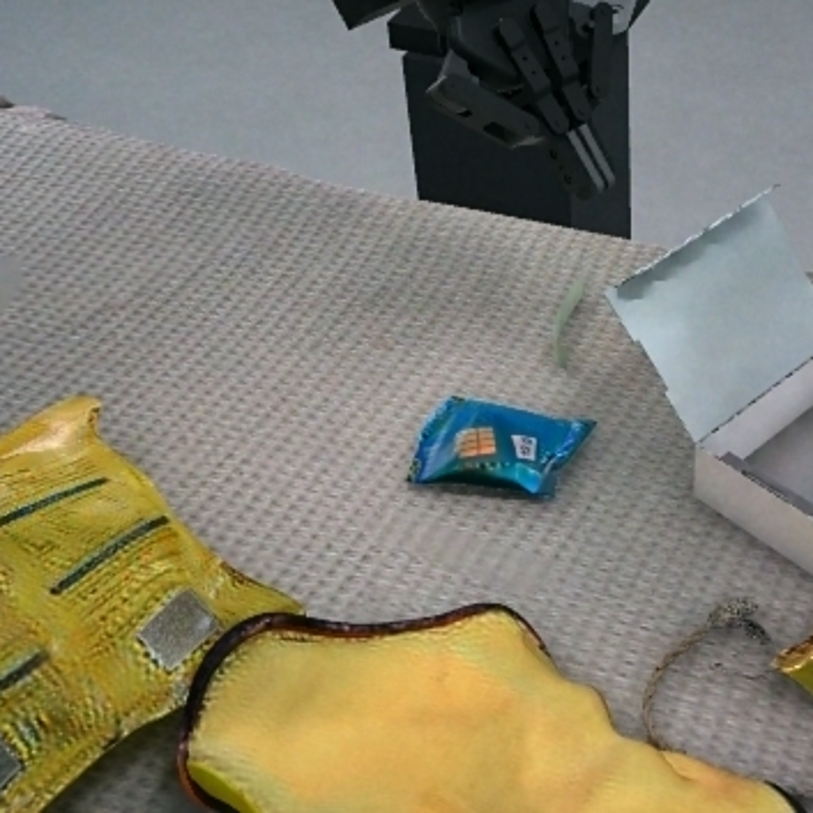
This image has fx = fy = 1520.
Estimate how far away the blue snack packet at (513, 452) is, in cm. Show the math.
Real span: about 8.6 cm
Edges: (419, 436), (567, 462)
Span in the image = sqrt((567 - 419)^2 + (462 - 436)^2) = 150 px
Distance = focal length * real span / span in the image = 1520 * 8.6 / 150 = 87.1 cm
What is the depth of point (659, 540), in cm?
79.3
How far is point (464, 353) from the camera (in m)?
0.916
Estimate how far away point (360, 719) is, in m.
0.670
